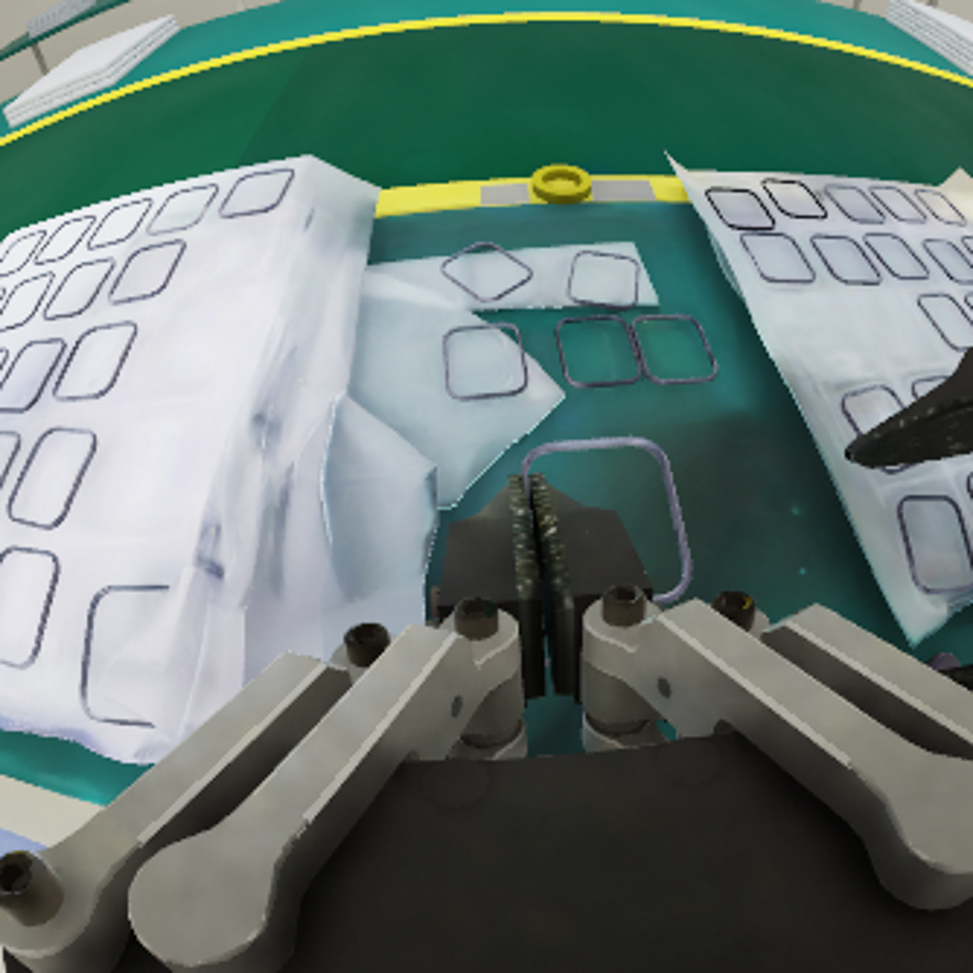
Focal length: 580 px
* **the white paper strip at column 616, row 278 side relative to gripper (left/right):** right
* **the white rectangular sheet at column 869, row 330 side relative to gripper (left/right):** right
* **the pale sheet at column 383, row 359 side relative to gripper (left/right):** left
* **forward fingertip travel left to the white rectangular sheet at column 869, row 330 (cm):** 12.7
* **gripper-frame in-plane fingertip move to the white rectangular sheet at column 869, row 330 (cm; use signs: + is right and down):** [18.5, -3.2]
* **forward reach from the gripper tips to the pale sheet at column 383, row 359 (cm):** 13.8
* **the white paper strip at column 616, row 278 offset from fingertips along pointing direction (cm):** 17.6
